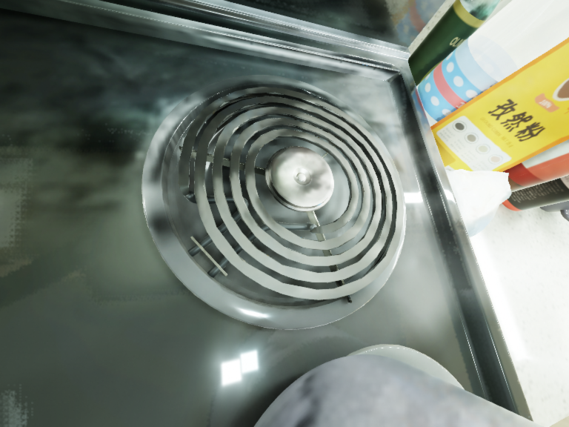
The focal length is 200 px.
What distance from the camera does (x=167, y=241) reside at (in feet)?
0.462

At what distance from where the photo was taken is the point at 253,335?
14.3 cm

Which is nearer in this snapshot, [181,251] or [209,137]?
[181,251]

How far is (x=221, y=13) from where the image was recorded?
0.198 meters

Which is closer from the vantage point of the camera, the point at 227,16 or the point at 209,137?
the point at 209,137

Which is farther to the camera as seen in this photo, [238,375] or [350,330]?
[350,330]

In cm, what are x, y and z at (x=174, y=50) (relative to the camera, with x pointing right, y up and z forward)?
(-10.5, 15.5, 19.3)

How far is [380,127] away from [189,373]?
0.289m

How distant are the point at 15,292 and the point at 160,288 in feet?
0.245

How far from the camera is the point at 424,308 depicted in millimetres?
186

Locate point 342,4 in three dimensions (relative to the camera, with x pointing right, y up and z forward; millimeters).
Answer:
(61, 218, 211)

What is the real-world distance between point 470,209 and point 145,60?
14.23 inches

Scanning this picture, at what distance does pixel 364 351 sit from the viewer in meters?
0.157

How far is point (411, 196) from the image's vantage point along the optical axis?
0.724ft

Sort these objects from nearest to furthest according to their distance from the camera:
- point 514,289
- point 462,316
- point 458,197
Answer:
point 462,316 < point 458,197 < point 514,289

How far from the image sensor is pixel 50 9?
0.165 meters

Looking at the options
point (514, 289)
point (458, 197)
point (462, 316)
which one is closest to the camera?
point (462, 316)

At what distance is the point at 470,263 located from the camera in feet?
0.636

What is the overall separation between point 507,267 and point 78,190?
507 millimetres

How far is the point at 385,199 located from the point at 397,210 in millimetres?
15

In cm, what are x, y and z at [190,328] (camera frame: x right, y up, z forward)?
(-6.3, -7.7, 13.4)

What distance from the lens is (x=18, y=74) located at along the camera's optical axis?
151mm

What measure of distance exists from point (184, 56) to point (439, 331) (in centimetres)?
35.0
